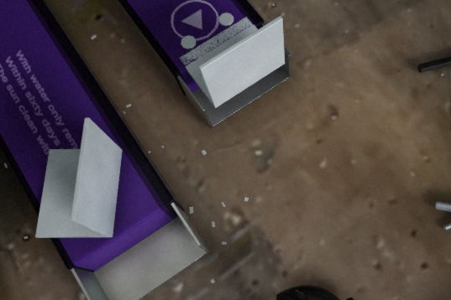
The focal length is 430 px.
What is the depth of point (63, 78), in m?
0.215
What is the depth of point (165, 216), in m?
0.205
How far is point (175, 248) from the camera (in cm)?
21.0
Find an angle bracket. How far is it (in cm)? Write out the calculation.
Position in the image: (68, 187)
Edges: (45, 175), (118, 183)
Apparent span = √((118 − 45)² + (183 − 175)²) = 73 px
Actual span ≈ 3.5 cm
Distance = focal length × actual span ÷ apparent span = 430 × 3.5 ÷ 73 = 20.6 cm
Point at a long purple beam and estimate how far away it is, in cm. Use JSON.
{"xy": [215, 47], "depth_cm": 21.8}
